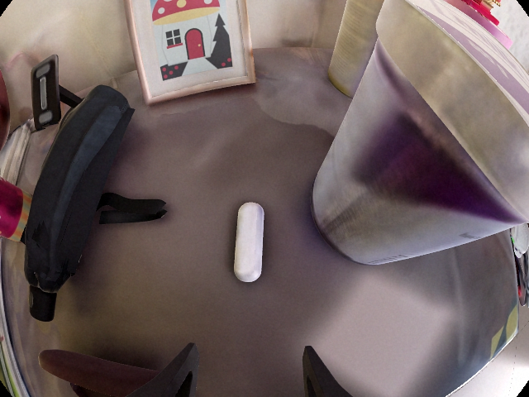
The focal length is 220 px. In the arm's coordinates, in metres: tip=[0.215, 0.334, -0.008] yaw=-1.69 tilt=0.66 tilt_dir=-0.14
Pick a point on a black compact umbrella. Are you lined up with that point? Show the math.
Black compact umbrella: pixel (82, 152)
Where the gripper would land if it went straight down: (254, 323)
Error right in the image ≈ -0.174 m
Error up in the image ≈ 0.143 m
Image right, in the arm's axes = (cos(yaw), sin(yaw)) = (cos(-1.69), sin(-1.69)) = (-0.119, -0.993)
Image up, in the arm's axes = (-sin(yaw), cos(yaw)) = (0.993, -0.119)
Move = error right × image right + error up × image up = -0.174 × (-0.119, -0.993) + 0.143 × (0.993, -0.119) = (0.163, 0.156) m
Goal = tip + move = (0.215, 0.334) + (0.163, 0.156) = (0.378, 0.490) m
Length of the move = √(0.163² + 0.156²) = 0.226 m
Lined up (within 0.02 m)? 0.226 ≥ 0.02, so no
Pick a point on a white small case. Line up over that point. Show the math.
White small case: pixel (246, 244)
Where the gripper would land if it went straight down: (254, 323)
Error right in the image ≈ -0.006 m
Error up in the image ≈ 0.069 m
Image right, in the arm's axes = (cos(yaw), sin(yaw)) = (cos(-1.69), sin(-1.69)) = (-0.119, -0.993)
Image up, in the arm's axes = (-sin(yaw), cos(yaw)) = (0.993, -0.119)
Move = error right × image right + error up × image up = -0.006 × (-0.119, -0.993) + 0.069 × (0.993, -0.119) = (0.069, -0.002) m
Goal = tip + move = (0.215, 0.334) + (0.069, -0.002) = (0.284, 0.332) m
Length of the move = √(0.069² + (-0.002)²) = 0.069 m
Lined up already (within 0.02 m)? 0.069 ≥ 0.02, so no
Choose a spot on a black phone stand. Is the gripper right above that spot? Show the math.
Black phone stand: pixel (43, 115)
Where the gripper would land if it went straight down: (254, 323)
Error right in the image ≈ -0.306 m
Error up in the image ≈ 0.218 m
Image right, in the arm's axes = (cos(yaw), sin(yaw)) = (cos(-1.69), sin(-1.69)) = (-0.119, -0.993)
Image up, in the arm's axes = (-sin(yaw), cos(yaw)) = (0.993, -0.119)
Move = error right × image right + error up × image up = -0.306 × (-0.119, -0.993) + 0.218 × (0.993, -0.119) = (0.253, 0.278) m
Goal = tip + move = (0.215, 0.334) + (0.253, 0.278) = (0.468, 0.612) m
Length of the move = √(0.253² + 0.278²) = 0.376 m
Lined up (within 0.02 m)? 0.376 ≥ 0.02, so no
